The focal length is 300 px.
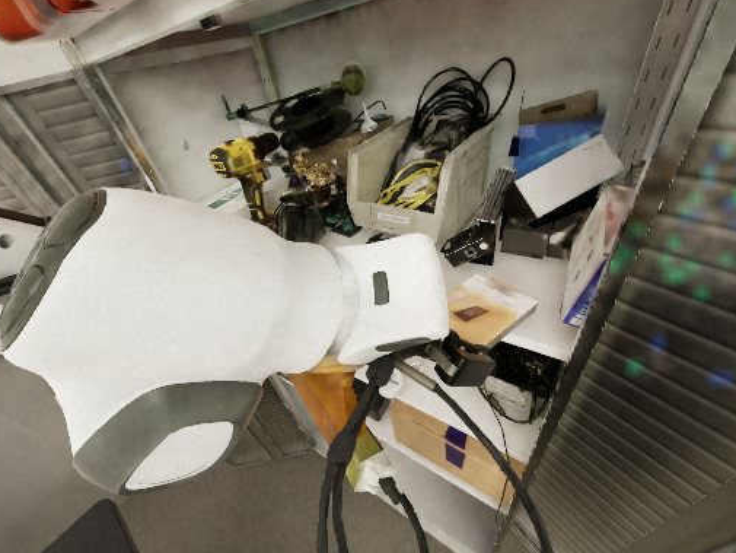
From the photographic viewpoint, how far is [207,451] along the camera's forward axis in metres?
0.17

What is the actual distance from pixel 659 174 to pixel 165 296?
28.7 centimetres

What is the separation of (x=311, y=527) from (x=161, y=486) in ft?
5.01

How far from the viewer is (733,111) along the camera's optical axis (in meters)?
0.18

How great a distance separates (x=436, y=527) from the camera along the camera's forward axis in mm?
1248

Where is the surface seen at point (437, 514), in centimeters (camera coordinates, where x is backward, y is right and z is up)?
(-126.6, 27.8, -96.8)

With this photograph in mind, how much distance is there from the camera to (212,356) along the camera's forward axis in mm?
134

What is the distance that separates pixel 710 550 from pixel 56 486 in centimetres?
203.1

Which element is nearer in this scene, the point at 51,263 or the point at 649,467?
the point at 51,263

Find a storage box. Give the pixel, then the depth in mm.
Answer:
[459, 165], 531 mm

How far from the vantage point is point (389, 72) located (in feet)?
2.29

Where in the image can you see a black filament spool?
(308, 124)

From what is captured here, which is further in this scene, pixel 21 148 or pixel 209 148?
pixel 209 148

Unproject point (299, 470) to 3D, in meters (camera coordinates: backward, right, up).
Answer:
(-1.523, -0.354, -0.975)

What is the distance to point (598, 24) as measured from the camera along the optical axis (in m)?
0.50

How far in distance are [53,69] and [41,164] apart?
691mm

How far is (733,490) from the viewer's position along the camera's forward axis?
276 mm

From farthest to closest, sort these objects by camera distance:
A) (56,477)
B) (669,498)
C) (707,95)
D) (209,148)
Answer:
(56,477), (209,148), (669,498), (707,95)

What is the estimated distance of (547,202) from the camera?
1.497 ft
